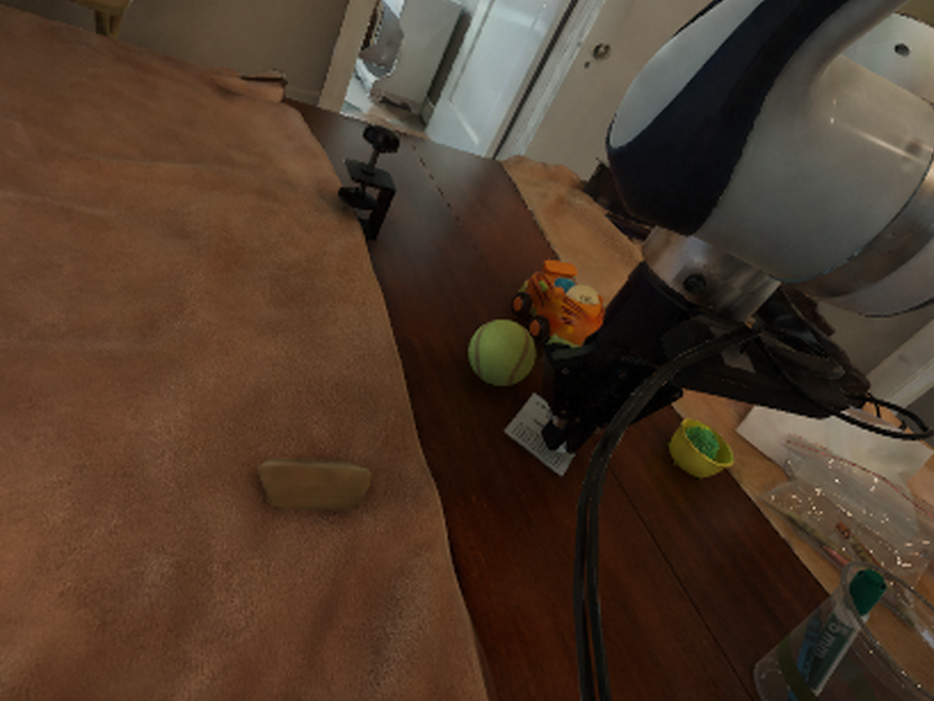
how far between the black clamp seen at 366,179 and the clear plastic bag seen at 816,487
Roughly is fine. Looks like 23 inches.
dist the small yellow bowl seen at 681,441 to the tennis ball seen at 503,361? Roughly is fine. 8 inches
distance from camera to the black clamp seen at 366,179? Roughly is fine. Its depth is about 25 inches.
